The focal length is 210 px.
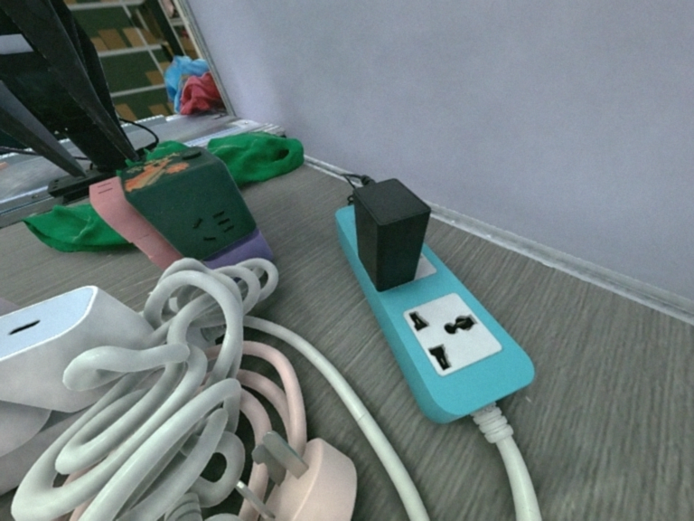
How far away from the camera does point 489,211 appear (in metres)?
0.262

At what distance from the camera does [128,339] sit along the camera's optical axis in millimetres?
93

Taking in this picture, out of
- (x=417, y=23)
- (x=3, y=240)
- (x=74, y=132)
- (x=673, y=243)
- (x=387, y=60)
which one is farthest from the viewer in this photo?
(x=74, y=132)

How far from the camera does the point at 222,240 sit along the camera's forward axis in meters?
0.155

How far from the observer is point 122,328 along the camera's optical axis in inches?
3.60

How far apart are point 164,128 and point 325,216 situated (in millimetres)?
723

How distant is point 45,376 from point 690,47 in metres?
0.370

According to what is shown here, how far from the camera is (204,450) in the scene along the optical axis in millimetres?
76

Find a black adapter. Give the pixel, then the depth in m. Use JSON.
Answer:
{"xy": [402, 229], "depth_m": 0.090}

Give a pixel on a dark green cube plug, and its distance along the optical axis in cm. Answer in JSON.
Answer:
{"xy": [181, 200], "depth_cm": 12.6}

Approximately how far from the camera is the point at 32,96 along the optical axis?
260 mm

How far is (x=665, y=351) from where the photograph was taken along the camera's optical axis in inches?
4.50

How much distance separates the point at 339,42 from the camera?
0.280 m

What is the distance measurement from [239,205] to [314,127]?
34.8 centimetres

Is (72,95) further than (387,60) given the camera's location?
No

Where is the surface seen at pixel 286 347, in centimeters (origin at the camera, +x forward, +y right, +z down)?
(13.8, -4.0, 5.8)

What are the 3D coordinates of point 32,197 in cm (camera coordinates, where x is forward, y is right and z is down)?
(34.1, -52.1, -10.4)

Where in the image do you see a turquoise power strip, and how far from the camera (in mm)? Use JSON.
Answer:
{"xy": [489, 366], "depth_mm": 91}

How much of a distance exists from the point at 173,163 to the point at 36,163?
75.5cm

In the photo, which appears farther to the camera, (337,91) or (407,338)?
(337,91)
